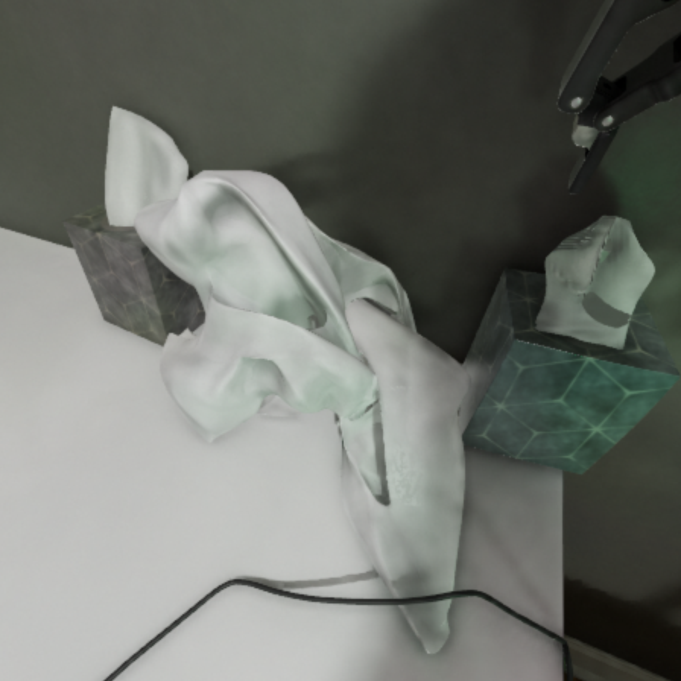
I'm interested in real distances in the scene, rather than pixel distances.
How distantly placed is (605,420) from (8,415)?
53.2cm

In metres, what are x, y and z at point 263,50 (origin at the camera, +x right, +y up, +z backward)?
(-0.070, 0.242, -0.365)

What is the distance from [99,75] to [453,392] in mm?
483

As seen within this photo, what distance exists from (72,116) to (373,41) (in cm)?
36.4

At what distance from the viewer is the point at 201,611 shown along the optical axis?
246 mm

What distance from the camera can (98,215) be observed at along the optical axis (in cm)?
40.9

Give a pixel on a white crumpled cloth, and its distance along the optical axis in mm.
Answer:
[394,462], 302 mm

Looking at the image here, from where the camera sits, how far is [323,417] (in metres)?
0.389

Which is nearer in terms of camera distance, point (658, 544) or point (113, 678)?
point (113, 678)

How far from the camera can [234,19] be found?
1.174 feet

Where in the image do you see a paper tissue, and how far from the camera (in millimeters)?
(599,288), 323 millimeters

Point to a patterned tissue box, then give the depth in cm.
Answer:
[555,411], 32.5 cm

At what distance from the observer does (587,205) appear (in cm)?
35.3

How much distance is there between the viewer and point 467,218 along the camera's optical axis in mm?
388

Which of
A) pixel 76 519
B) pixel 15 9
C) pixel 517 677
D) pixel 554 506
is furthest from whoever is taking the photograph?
pixel 15 9

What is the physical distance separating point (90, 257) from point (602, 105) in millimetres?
439

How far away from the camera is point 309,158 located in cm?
40.4

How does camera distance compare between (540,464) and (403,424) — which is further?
(540,464)

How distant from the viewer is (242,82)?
0.385m

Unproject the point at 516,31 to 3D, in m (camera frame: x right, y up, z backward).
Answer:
(0.115, 0.205, -0.309)
